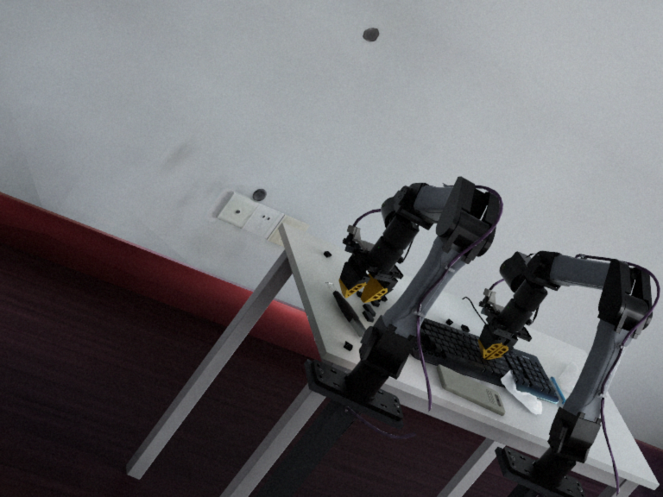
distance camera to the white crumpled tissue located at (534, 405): 3.62 m
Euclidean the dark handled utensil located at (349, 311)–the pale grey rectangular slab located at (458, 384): 0.28 m
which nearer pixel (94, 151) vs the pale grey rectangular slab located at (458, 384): the pale grey rectangular slab located at (458, 384)
